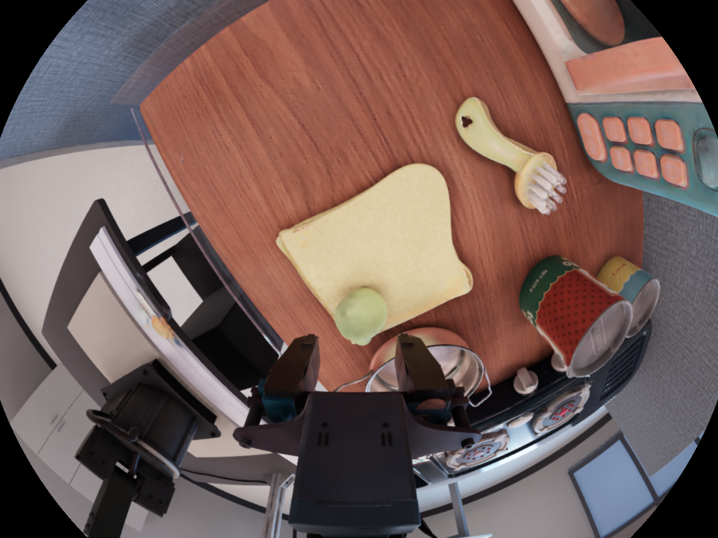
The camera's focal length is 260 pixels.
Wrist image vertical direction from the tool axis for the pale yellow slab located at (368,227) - up
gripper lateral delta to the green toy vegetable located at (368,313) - right: 0.6 centimetres
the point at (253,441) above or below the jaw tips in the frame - below
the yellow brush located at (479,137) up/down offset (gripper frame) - up: 11.8 centimetres
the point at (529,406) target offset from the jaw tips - right: 17.1 centimetres, down: 10.8 centimetres, forward: 1.2 centimetres
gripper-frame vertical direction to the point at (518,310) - down
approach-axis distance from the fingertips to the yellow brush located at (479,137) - 4.5 centimetres
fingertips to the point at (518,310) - 15.4 centimetres
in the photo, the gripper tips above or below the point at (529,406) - above
